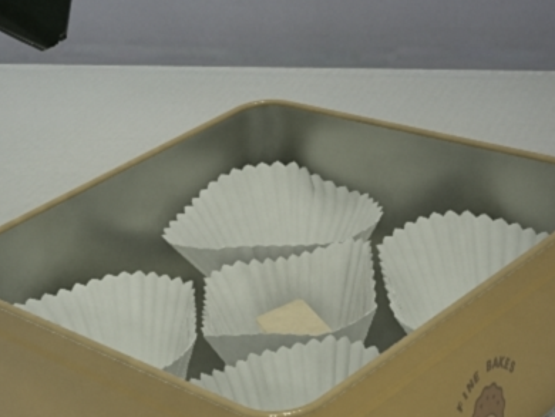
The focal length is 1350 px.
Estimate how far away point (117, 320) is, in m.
0.505
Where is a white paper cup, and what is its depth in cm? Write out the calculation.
Location: (271, 222)
Edges: (162, 235), (358, 192)
Size in pixels = √((358 − 162)² + (235 − 192)²) = 201 px
True size ≈ 8.3 cm
Distance from the camera = focal length × true size / size in pixels = 1350 × 8.3 / 201 = 55.7 cm
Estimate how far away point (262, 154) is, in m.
0.567
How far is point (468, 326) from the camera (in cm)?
39.7
